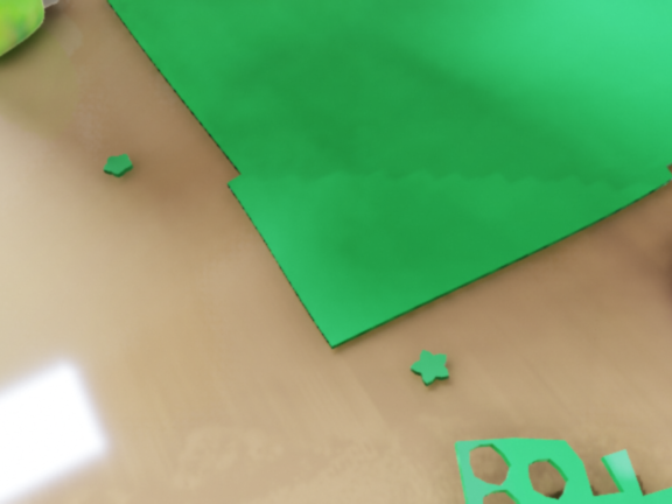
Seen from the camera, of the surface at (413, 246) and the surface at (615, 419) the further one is the surface at (413, 246).
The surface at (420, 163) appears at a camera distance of 18.3 cm.
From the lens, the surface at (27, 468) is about 14.4 cm away.
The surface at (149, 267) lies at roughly 17.2 cm from the camera.
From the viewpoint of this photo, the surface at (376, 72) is 20.6 cm away.
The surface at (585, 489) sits 12.4 cm from the camera.
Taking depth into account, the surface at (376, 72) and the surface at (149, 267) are 8.0 cm apart.
